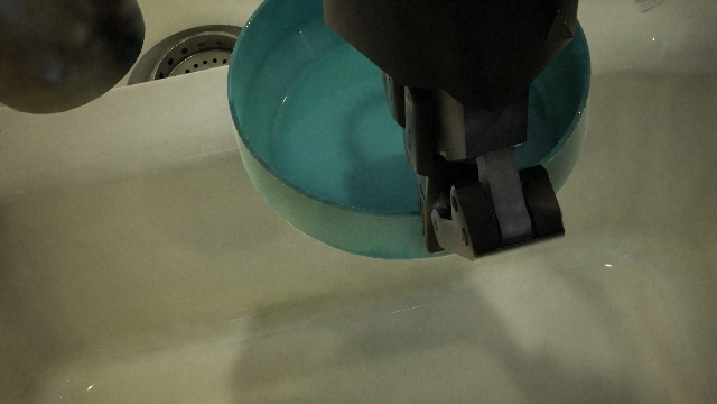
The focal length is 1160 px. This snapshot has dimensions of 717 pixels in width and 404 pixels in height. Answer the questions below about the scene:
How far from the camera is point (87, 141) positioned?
1.879 ft

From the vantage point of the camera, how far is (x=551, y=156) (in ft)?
1.416

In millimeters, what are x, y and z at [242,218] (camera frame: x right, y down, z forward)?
(-62, 9, 621)

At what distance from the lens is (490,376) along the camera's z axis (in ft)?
2.220

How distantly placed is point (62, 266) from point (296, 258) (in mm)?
129

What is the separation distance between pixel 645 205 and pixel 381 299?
16.5 cm

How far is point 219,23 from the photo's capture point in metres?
0.848

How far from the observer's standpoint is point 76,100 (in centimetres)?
33.5

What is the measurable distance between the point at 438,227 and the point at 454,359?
0.320m

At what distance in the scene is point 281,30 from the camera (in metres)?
0.512

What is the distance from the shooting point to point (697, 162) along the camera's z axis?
62.8 centimetres

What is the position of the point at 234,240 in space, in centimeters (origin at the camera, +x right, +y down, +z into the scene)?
(-6.8, 2.1, 63.5)

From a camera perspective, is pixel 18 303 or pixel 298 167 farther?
pixel 18 303

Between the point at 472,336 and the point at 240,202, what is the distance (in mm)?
171

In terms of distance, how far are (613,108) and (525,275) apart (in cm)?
13.4

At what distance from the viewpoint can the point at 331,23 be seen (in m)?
0.325

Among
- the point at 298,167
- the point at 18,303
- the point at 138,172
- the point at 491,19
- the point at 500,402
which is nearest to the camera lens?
the point at 491,19

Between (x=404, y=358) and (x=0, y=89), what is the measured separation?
397 mm

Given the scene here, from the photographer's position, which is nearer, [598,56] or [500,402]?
[598,56]

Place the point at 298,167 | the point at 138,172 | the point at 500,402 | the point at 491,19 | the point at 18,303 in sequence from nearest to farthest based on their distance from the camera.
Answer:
the point at 491,19
the point at 298,167
the point at 138,172
the point at 18,303
the point at 500,402

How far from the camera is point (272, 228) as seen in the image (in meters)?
0.634

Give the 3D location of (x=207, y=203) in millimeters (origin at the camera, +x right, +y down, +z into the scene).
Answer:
(-78, 1, 605)

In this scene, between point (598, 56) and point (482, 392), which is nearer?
point (598, 56)
